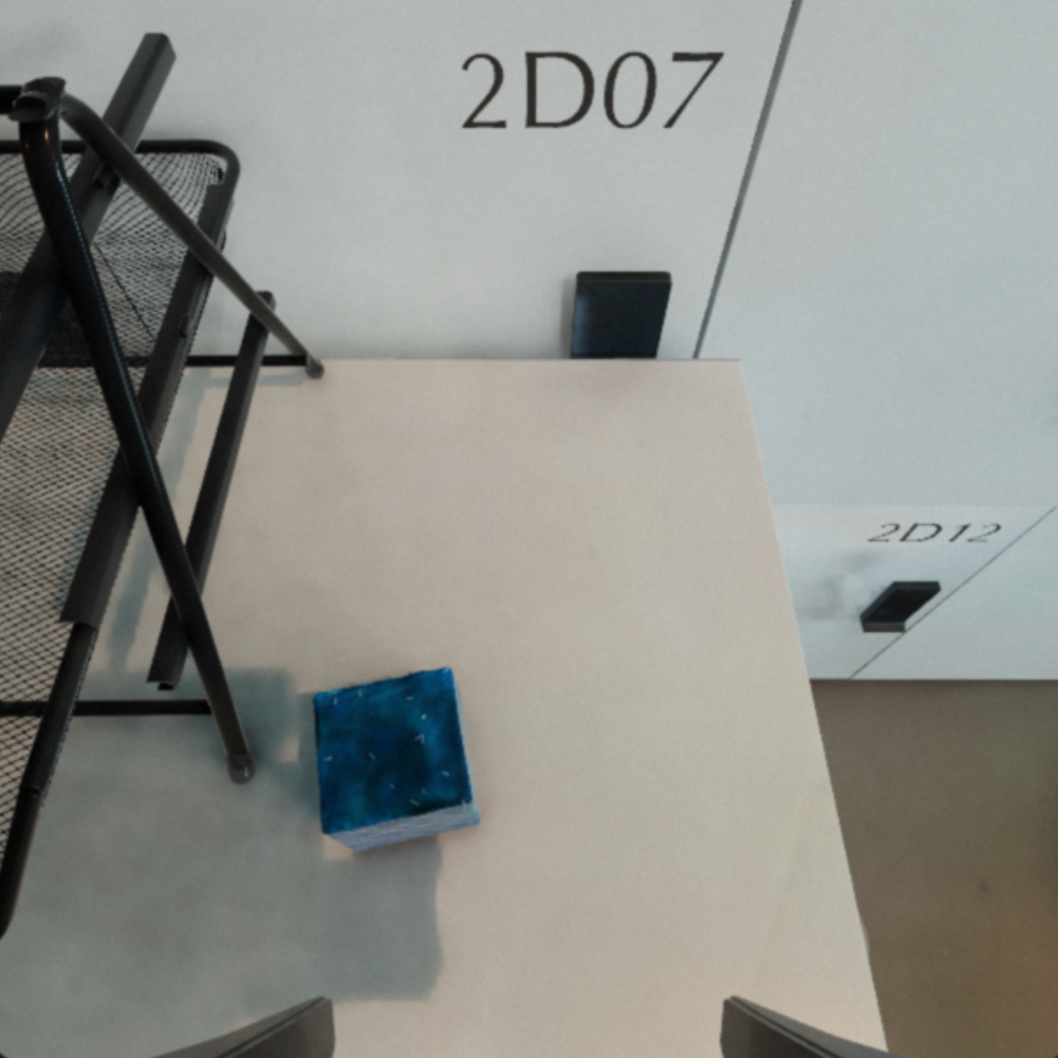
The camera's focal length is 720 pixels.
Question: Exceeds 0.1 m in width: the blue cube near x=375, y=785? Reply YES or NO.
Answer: NO

